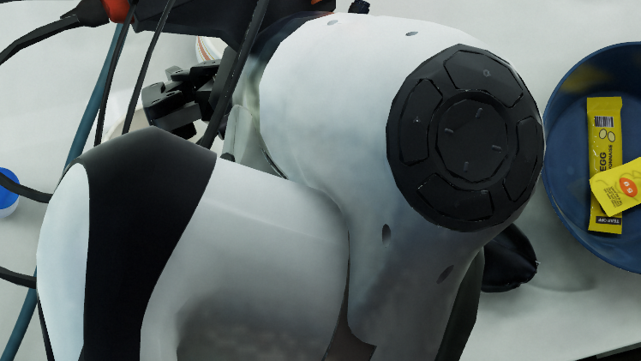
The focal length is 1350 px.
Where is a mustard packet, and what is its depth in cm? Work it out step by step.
Pixel: (609, 183)
Edges: (614, 168), (629, 208)
Apparent span = √((629 - 614)² + (208 - 168)²) = 43 px
Physical span ≈ 3.3 cm
Distance from the camera = focal length × physical span / apparent span = 1350 × 3.3 / 43 = 103.6 cm
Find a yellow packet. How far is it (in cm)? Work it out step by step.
Pixel: (599, 130)
Edges: (587, 138), (621, 138)
Apparent span = 621 - 587 = 34 px
Physical span ≈ 2.7 cm
Distance from the camera = focal length × physical span / apparent span = 1350 × 2.7 / 34 = 107.2 cm
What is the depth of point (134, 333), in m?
0.497
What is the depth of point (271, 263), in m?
0.530
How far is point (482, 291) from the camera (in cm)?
100.5
